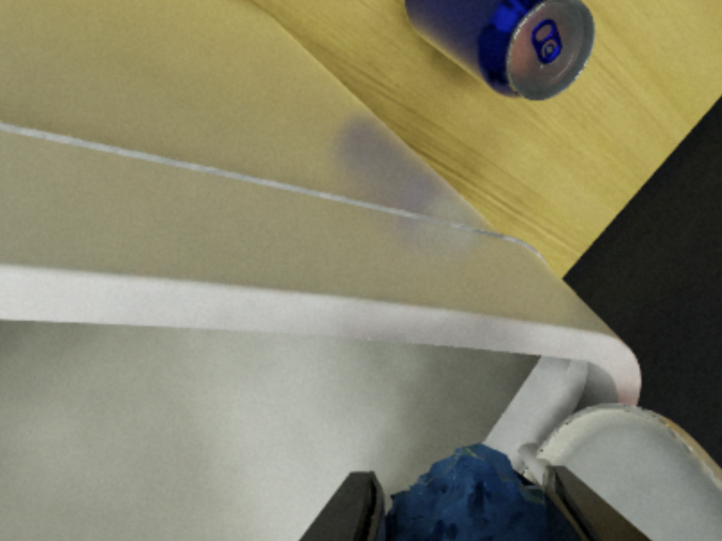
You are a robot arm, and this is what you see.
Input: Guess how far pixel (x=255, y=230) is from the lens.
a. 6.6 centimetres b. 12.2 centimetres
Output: b
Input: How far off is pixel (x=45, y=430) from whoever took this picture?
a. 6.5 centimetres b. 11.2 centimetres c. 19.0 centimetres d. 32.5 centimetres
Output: d
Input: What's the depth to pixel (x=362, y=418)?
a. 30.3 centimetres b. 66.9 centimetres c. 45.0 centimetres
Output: a
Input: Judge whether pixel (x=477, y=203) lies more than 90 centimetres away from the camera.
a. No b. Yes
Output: a
